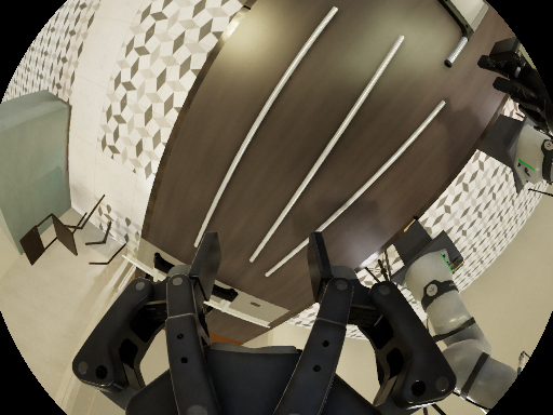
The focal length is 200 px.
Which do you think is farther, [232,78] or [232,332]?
[232,332]

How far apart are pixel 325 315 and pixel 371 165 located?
36.8 centimetres

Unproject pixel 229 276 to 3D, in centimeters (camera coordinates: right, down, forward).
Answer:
(-13.7, 20.0, 56.1)

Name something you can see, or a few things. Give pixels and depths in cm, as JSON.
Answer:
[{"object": "long straight rod", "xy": [395, 156], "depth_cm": 34.4}, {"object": "flat panel", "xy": [247, 310], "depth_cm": 65.8}]

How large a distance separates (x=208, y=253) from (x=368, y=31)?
40.7 cm

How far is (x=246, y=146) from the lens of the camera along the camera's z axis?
35.8 centimetres

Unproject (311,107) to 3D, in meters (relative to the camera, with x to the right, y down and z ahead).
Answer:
(0.061, -0.174, 0.321)

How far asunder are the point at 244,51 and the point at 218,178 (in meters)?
0.253

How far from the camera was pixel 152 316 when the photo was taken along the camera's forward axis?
0.244ft

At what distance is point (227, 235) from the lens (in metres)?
0.478

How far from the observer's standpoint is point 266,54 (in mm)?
275

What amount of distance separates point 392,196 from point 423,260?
0.265 meters

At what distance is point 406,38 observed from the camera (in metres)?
0.226

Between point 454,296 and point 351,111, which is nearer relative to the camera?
point 351,111

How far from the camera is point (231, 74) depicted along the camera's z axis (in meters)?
0.295

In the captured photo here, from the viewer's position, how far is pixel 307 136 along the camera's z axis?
349 mm

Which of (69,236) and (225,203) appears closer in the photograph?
(225,203)

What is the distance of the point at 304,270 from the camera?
1.738 ft
